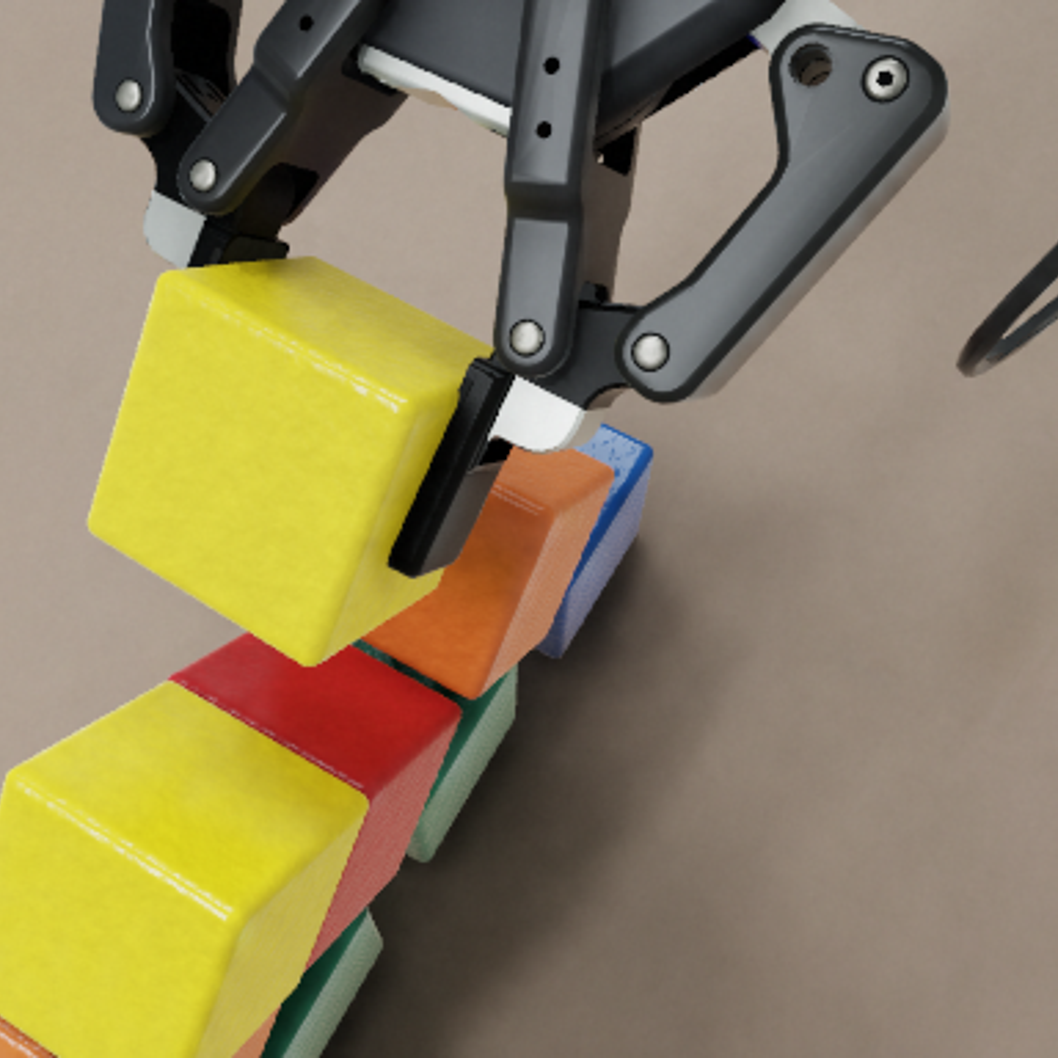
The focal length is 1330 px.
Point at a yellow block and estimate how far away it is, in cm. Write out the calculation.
Position in the image: (254, 433)
Endpoints: (121, 406), (415, 492)
Apparent size = sqrt((415 - 121)^2 + (492 - 406)^2) = 306 px
Physical size: about 5.0 cm
Depth = focal length * physical size / apparent size = 1330 * 5.0 / 306 = 21.7 cm
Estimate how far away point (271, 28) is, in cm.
20.8
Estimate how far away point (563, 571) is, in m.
0.314
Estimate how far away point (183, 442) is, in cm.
21.3
